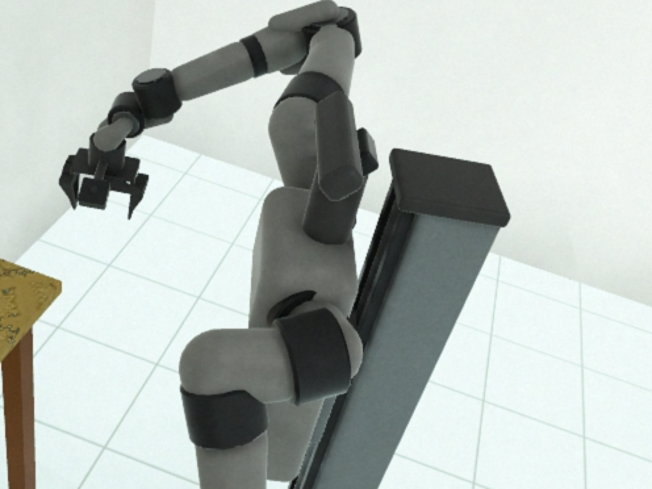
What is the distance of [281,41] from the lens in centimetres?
115.1

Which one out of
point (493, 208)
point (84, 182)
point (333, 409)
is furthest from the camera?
point (84, 182)

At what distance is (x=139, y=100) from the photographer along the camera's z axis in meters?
1.117

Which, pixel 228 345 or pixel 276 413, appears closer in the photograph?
pixel 228 345

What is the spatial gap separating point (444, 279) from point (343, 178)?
0.216m

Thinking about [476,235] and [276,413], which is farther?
[276,413]

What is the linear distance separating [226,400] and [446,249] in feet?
1.006

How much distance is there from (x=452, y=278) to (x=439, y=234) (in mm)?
69

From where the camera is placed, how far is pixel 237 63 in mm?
1138

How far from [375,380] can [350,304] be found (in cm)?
18.6

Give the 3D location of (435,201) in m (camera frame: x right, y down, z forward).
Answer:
(0.120, -0.047, 0.831)

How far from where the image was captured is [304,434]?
1023 mm

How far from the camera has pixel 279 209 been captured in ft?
3.044

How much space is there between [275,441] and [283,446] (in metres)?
0.016

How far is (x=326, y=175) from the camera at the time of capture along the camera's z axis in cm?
76.8

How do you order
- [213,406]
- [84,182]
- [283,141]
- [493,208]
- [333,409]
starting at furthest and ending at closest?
[84,182]
[333,409]
[283,141]
[493,208]
[213,406]

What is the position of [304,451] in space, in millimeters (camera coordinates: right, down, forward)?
(-30, 291, 1056)

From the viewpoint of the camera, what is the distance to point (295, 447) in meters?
1.040

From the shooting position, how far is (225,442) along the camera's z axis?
30.12 inches

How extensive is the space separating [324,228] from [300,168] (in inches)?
5.13

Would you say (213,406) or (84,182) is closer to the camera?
(213,406)

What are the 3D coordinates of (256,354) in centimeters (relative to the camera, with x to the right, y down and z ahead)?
(-7.1, 11.3, 76.9)

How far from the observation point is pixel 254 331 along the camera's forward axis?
0.792m
